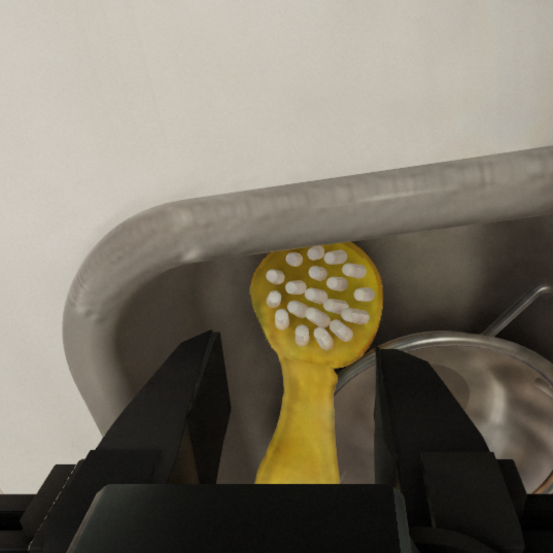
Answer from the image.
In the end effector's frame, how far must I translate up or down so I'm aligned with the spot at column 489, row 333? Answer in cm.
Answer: 1.3 cm down
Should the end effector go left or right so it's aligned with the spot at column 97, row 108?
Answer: left
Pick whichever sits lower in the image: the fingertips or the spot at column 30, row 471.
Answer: the spot at column 30, row 471
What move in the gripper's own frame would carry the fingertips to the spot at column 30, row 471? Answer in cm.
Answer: 8.3 cm left, 4.6 cm down, 1.1 cm forward
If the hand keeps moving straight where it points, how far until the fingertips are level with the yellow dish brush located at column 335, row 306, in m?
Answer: 0.032 m
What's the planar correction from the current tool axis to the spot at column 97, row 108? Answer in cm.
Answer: 3.9 cm left, 5.6 cm up
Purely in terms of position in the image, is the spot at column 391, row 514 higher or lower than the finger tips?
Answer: lower
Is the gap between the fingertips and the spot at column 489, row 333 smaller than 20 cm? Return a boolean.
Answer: true
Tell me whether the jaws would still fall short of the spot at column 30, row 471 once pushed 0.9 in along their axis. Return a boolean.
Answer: false
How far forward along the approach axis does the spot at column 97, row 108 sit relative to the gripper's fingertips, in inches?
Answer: 0.4 in
